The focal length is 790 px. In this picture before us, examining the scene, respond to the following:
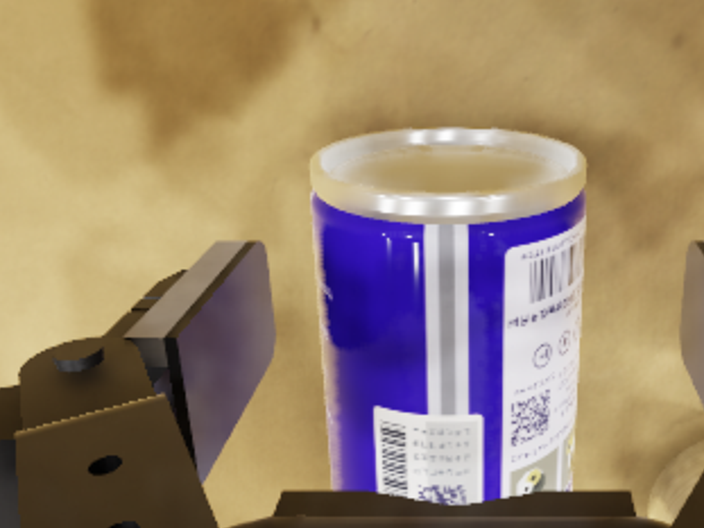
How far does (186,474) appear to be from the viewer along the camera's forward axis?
0.066m

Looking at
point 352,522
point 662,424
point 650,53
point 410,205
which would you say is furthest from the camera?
point 662,424

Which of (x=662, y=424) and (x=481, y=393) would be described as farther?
(x=662, y=424)

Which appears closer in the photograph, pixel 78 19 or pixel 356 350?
pixel 356 350

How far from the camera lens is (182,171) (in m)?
0.162

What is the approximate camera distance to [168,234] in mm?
168

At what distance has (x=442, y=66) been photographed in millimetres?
145

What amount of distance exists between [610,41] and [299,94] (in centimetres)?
5.8

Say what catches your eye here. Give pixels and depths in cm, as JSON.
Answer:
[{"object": "blue spray can", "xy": [462, 220], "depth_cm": 10.9}]

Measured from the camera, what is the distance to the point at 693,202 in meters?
0.146

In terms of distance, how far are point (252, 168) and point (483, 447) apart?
2.81 inches

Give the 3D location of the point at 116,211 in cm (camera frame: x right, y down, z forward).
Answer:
(-4.5, -1.0, 16.8)

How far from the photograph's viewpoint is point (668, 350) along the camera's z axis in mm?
158

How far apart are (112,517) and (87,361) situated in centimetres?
3.5

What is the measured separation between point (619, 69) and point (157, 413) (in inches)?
4.10

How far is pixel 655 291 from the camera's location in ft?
0.505

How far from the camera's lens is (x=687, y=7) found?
0.133 metres

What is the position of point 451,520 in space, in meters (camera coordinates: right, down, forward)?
(0.008, 0.021, 0.066)
